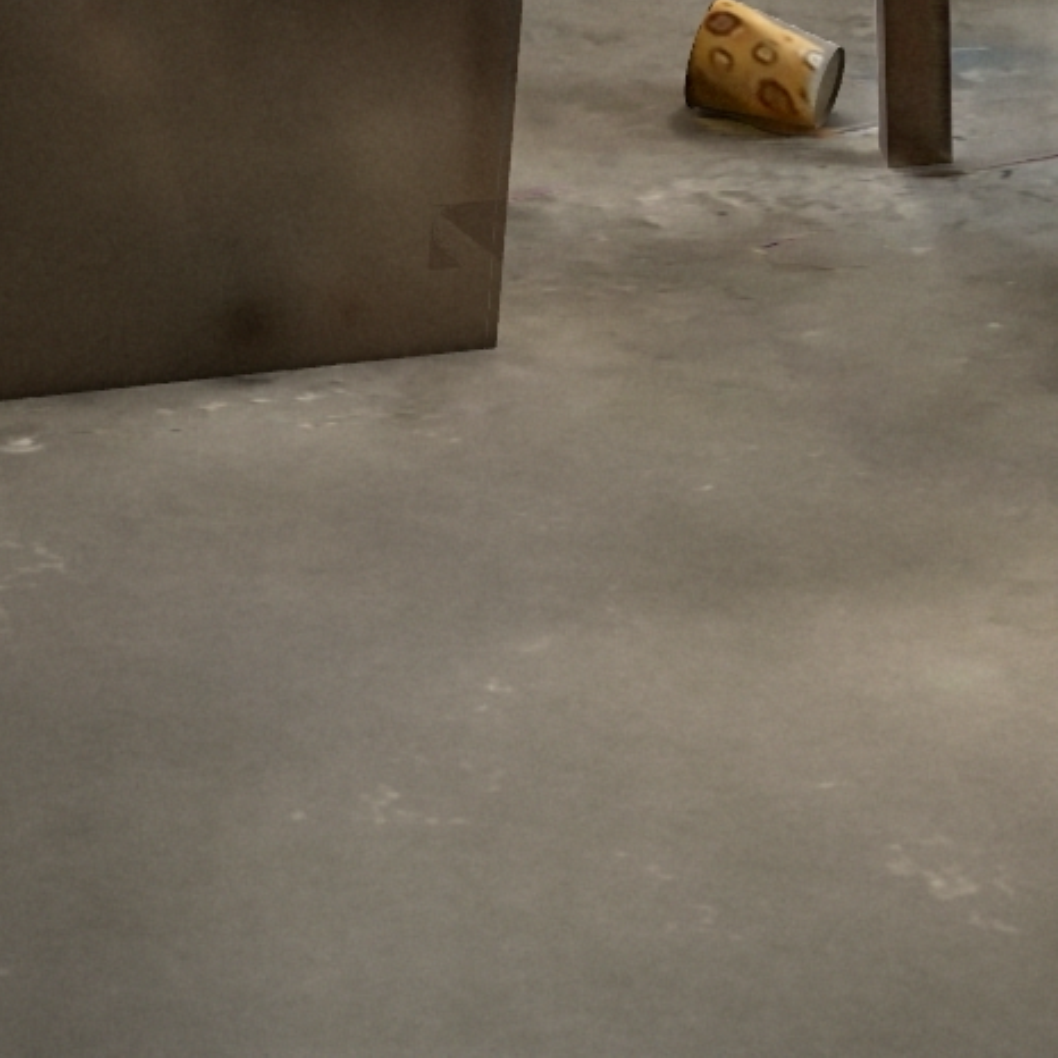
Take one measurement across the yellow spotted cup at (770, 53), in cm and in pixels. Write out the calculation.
Real size: about 6.6 cm
Edge pixels: (750, 115), (781, 20)
Size in the image = sqrt((781 - 750)^2 + (115 - 20)^2) = 100 px
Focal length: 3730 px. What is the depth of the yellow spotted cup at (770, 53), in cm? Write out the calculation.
Distance = focal length * real size / size in the image = 3730 * 6.6 / 100 = 246.2 cm
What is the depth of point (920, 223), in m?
2.332
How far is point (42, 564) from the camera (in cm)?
192.5
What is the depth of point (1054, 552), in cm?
192.3
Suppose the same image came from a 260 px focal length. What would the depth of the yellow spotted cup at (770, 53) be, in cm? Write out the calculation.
Distance = focal length * real size / size in the image = 260 * 6.6 / 100 = 17.2 cm
